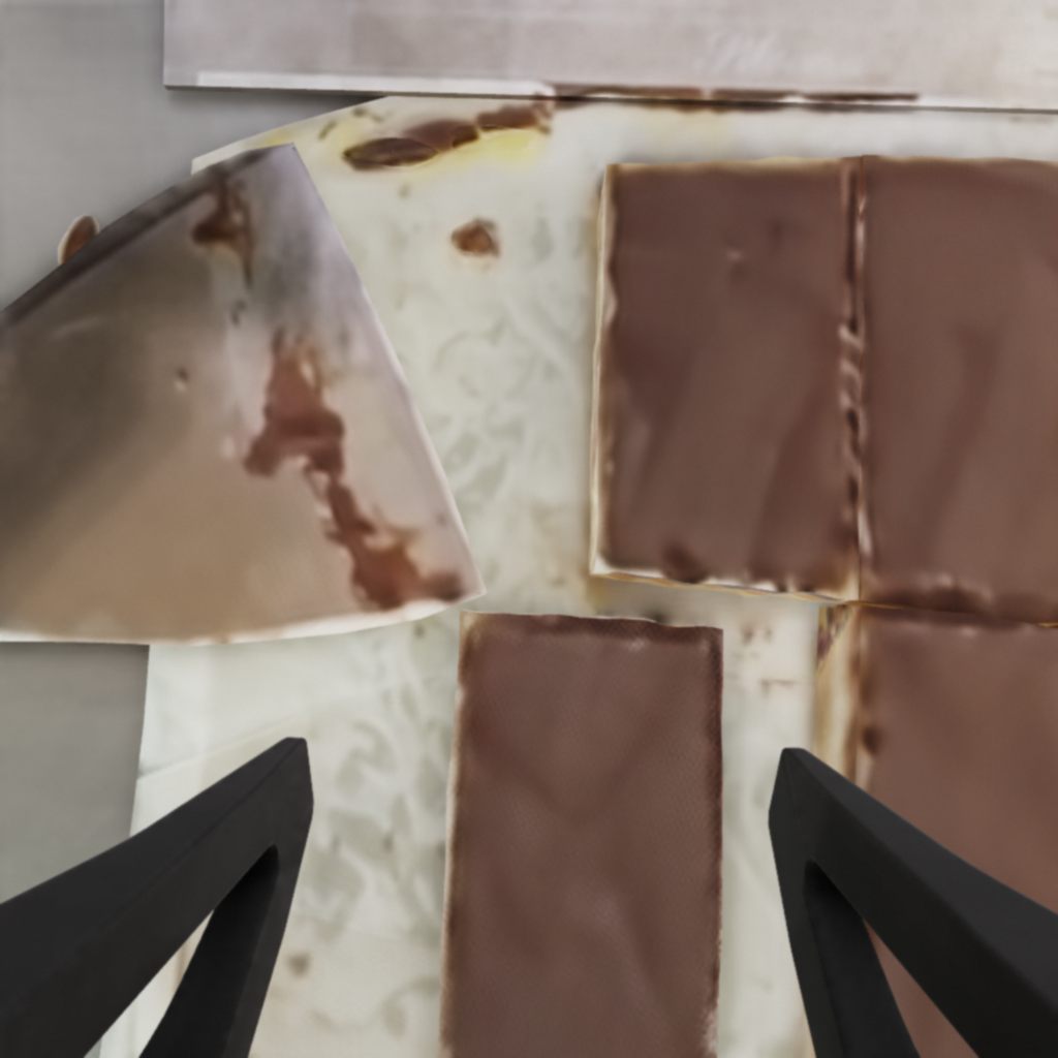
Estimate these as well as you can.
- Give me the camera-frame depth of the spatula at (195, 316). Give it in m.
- Around 0.186 metres
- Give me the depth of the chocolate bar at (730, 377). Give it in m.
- Around 0.162 metres
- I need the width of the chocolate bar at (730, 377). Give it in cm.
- Around 5.6 centimetres
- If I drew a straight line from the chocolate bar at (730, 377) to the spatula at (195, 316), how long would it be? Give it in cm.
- Around 12.9 centimetres
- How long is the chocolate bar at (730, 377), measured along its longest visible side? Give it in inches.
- Around 3.7 inches
